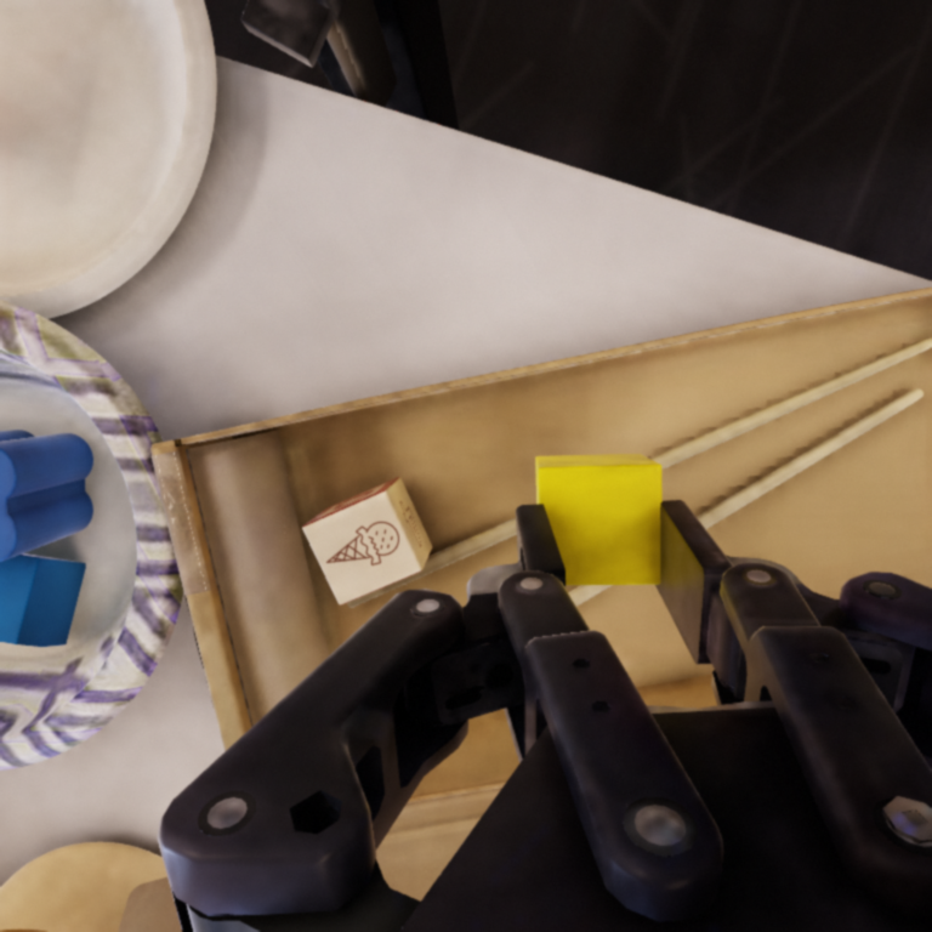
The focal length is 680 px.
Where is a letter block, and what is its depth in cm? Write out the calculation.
Pixel: (379, 538)
Edges: (349, 498), (389, 584)
Apparent size = sqrt((389 - 349)^2 + (584 - 498)^2) = 95 px
Physical size: about 3.0 cm
Depth = focal length * physical size / apparent size = 680 * 3.0 / 95 = 21.5 cm
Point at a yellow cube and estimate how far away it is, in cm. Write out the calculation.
Pixel: (598, 512)
Edges: (598, 455), (598, 584)
Apparent size = 584 - 455 = 129 px
Physical size: about 3.4 cm
Depth = focal length * physical size / apparent size = 680 * 3.4 / 129 = 17.9 cm
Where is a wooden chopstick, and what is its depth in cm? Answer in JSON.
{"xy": [850, 432], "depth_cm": 22.2}
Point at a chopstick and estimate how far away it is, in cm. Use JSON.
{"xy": [810, 396], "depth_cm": 22.2}
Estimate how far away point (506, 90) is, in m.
0.928
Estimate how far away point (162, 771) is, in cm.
25.6
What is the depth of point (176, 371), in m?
0.237
